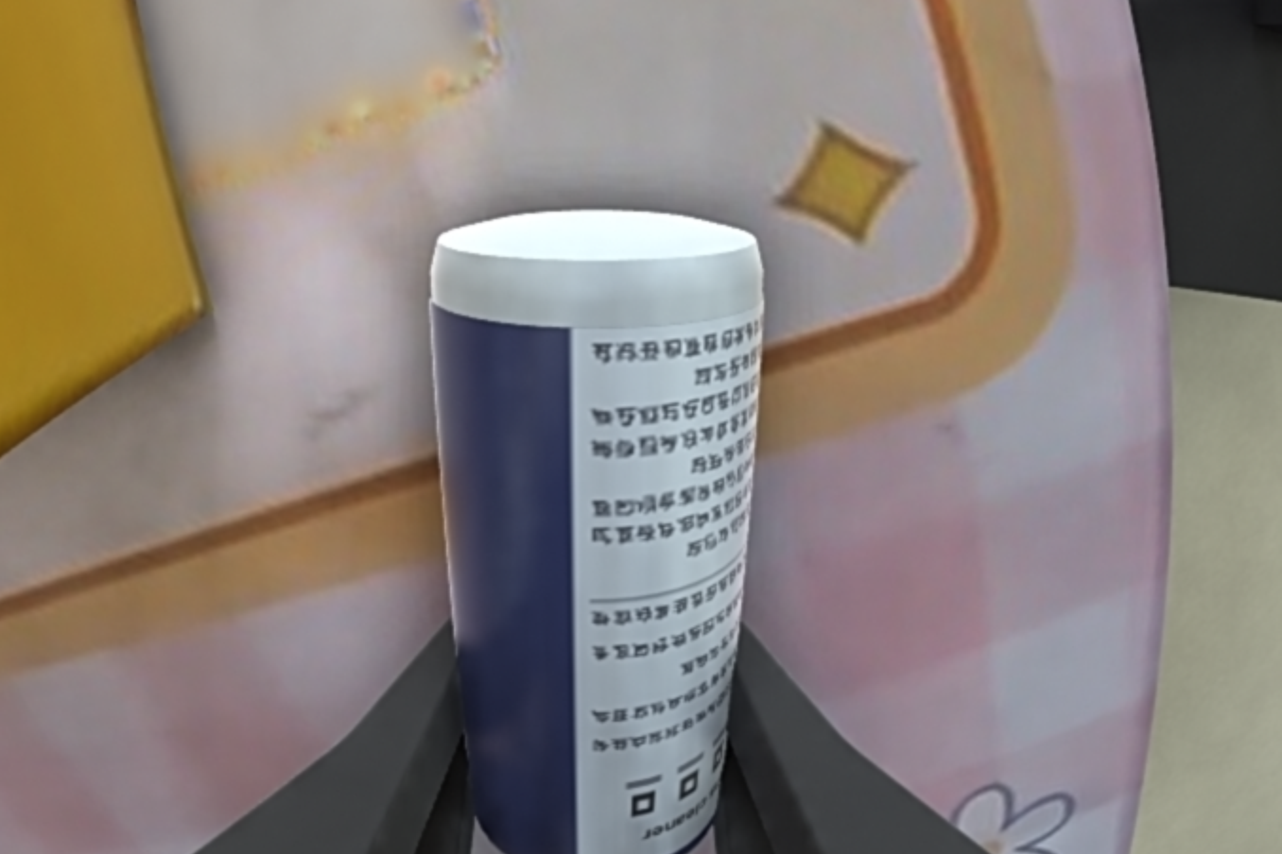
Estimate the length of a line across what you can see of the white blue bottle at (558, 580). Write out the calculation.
True size ≈ 2.9 cm
Opposite edges: (450, 580), (742, 580)
Size in the image = 742 - 450 = 292 px
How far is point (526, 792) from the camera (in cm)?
8.7
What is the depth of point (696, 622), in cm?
8.1
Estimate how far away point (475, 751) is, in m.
0.093
